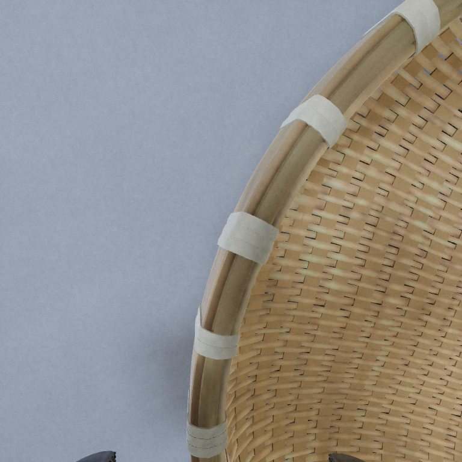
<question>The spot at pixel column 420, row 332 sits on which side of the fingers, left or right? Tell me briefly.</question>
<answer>Right for the spot at pixel column 420, row 332.</answer>
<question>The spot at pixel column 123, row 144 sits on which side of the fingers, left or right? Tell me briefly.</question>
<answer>Left for the spot at pixel column 123, row 144.</answer>
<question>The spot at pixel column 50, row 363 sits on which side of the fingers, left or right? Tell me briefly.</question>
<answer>Left for the spot at pixel column 50, row 363.</answer>
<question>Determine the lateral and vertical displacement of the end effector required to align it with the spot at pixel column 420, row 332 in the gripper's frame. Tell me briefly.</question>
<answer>Move the gripper 113 mm right and 13 mm up.</answer>
